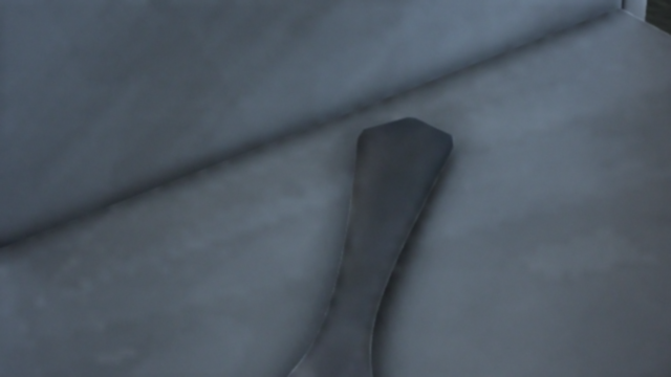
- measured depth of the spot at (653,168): 299 millimetres
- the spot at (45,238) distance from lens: 288 millimetres
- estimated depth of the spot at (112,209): 295 millimetres
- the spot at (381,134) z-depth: 309 millimetres
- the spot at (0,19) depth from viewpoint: 262 millimetres
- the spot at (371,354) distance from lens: 255 millimetres
